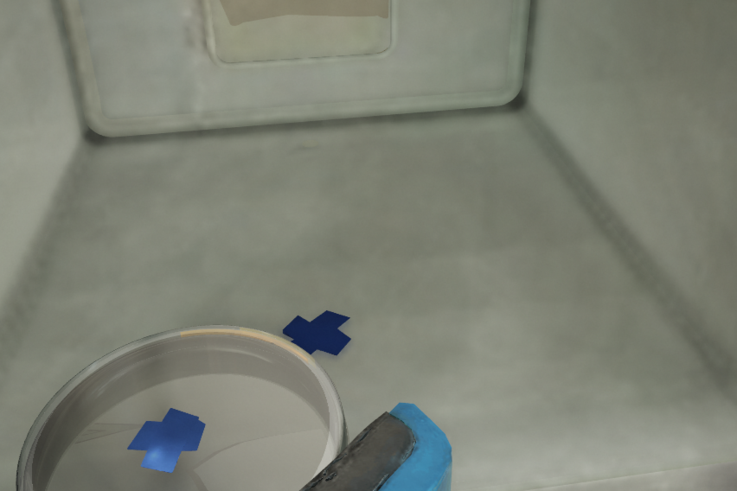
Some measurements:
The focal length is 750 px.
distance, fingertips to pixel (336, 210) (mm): 184
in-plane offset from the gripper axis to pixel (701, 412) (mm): right 152 / down 24
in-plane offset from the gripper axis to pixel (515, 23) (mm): right 107 / up 112
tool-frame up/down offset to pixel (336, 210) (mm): up 19
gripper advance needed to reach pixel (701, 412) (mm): 71
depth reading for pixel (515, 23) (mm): 445
